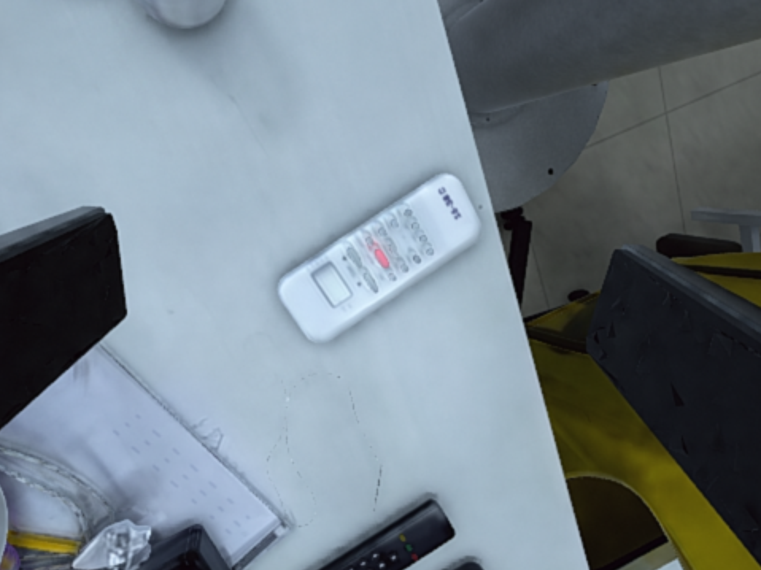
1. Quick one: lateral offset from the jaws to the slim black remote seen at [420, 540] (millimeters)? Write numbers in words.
right by forty-one millimetres
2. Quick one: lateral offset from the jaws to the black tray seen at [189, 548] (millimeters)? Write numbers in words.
left by one hundred fourteen millimetres
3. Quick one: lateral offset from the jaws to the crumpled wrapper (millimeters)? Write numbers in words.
left by one hundred forty millimetres
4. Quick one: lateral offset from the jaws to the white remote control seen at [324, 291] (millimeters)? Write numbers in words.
left by twenty-eight millimetres
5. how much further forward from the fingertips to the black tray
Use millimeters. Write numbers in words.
one hundred twenty millimetres
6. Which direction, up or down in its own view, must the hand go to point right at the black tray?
down
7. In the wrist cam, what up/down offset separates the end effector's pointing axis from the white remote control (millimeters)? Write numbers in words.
down by eighty millimetres
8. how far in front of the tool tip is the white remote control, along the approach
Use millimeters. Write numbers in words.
one hundred eighty-one millimetres
